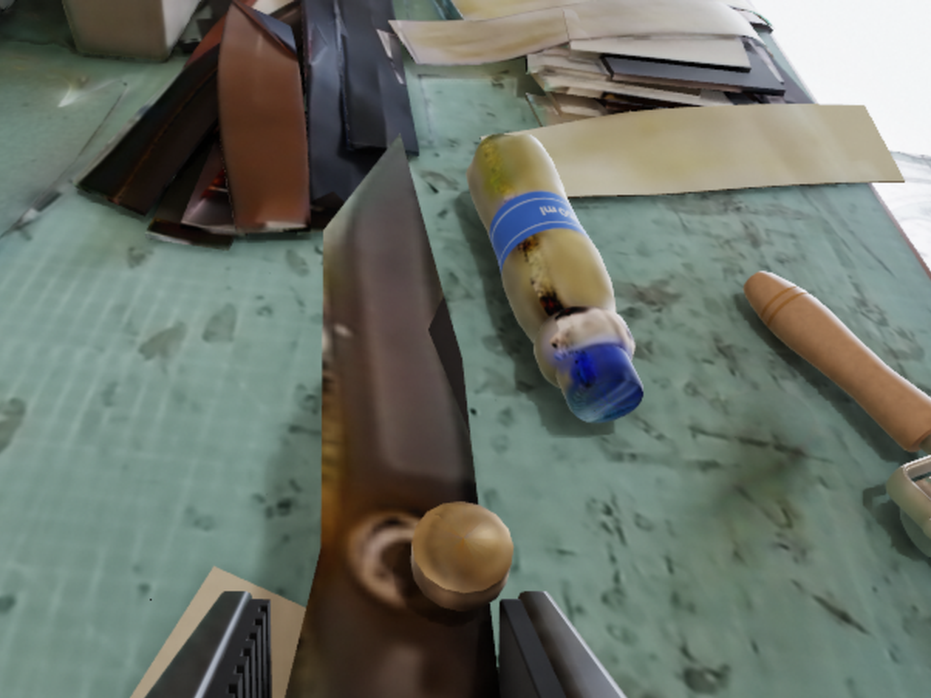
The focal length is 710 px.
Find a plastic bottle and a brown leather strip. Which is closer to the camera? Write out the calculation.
Plastic bottle: pixel (557, 314), depth ≈ 29.6 cm
Brown leather strip: pixel (262, 79), depth ≈ 44.2 cm
Depths: 29.6 < 44.2
Answer: plastic bottle
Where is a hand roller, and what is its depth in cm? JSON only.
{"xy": [930, 526], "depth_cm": 26.6}
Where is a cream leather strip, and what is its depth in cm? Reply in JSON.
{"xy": [747, 144], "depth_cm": 45.8}
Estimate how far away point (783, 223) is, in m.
0.43
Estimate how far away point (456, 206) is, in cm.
41.2
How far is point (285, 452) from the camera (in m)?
0.29
